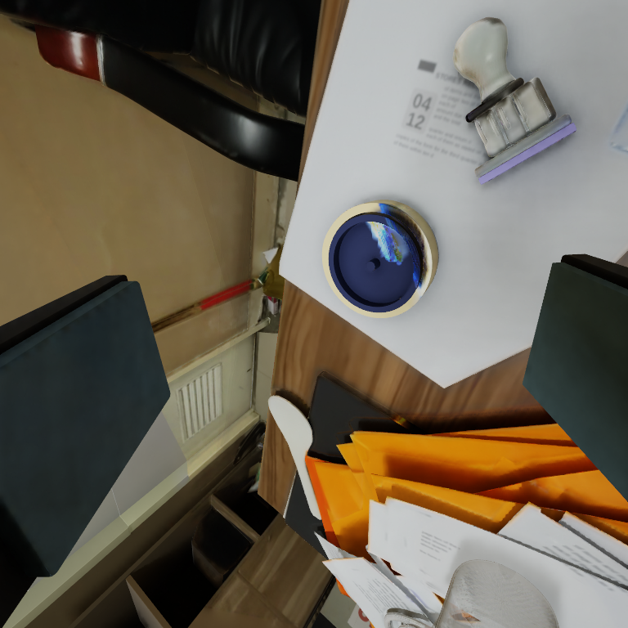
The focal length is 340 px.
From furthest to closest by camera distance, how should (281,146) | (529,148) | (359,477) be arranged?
(281,146) > (359,477) > (529,148)

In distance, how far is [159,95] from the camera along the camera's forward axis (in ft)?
1.63

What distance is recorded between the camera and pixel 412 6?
0.648 feet

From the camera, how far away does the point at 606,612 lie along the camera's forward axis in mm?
197

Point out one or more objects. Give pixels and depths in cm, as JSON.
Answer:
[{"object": "hand stamp", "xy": [513, 132], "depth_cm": 17.3}, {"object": "white utensil", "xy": [291, 421], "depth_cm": 40.8}]

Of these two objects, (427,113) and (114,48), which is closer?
(427,113)

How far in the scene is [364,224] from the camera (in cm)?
25.4

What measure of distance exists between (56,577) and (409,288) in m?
1.61

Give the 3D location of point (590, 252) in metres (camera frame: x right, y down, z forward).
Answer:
(0.159, -0.036, 0.193)

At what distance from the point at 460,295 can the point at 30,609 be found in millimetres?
1629

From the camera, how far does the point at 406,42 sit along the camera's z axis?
8.10 inches

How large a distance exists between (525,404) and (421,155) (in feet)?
0.64

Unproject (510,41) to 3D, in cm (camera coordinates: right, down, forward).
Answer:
(10.5, -14.6, 17.9)

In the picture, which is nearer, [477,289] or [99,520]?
[477,289]

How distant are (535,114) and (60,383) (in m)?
0.22

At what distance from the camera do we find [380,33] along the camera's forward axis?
21.2cm

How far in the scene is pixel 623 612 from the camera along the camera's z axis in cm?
19.1

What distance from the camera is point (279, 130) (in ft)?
1.43
